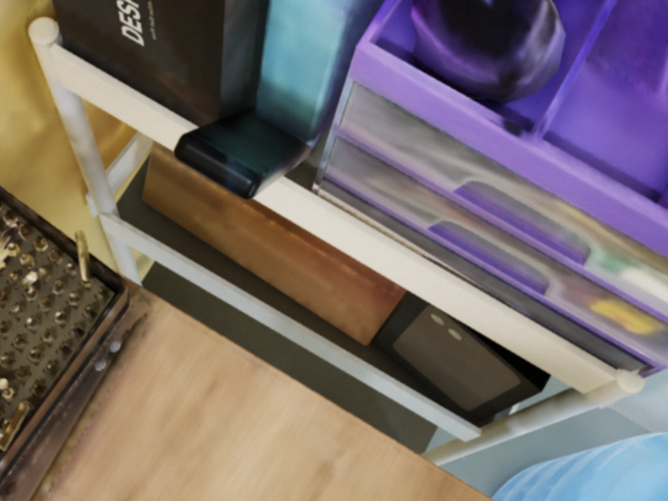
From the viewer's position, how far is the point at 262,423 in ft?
1.871

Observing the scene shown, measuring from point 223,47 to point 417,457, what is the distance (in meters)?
0.259

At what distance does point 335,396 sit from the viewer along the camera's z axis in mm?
1064

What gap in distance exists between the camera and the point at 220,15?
408 mm

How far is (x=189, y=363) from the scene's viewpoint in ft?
1.884

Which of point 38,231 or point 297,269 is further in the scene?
point 297,269

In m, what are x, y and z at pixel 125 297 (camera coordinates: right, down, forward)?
(-0.109, 0.025, 0.553)

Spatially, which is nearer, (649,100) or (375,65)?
(375,65)

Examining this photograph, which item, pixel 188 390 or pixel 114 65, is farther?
pixel 188 390

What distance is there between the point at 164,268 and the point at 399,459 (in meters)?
0.554

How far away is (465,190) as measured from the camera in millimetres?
444

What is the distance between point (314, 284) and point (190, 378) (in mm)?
214

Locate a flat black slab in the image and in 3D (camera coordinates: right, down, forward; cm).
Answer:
[248,168], at (-3.6, -3.4, 44.4)

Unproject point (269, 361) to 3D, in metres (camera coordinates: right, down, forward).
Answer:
(-0.065, 0.112, 1.065)

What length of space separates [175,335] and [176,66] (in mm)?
167

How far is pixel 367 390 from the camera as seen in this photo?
1.069m

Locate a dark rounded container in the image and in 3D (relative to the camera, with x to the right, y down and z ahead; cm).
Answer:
(510, 51), at (6.5, -7.3, 38.9)

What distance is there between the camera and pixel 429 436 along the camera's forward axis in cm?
106.4

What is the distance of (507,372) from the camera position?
0.642 meters
